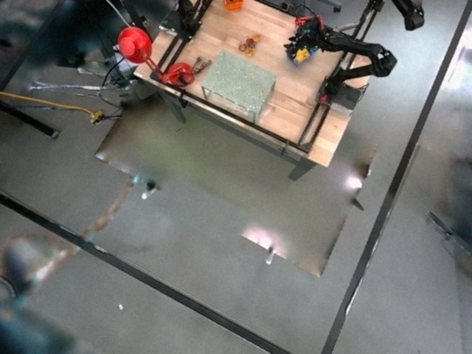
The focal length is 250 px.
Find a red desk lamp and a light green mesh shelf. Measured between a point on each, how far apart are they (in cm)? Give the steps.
Red desk lamp: pixel (180, 71), depth ~ 133.3 cm
Light green mesh shelf: pixel (254, 110), depth ~ 122.3 cm
Offset in the image plane ~ 45.5 cm
Depth offset = 133.3 - 122.3 = 11.0 cm
Total distance = sqrt(offset in the image plane**2 + depth offset**2) = sqrt(45.5**2 + 11.0**2) = 46.8 cm
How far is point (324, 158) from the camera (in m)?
1.32
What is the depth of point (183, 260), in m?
2.07
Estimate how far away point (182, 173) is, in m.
2.19
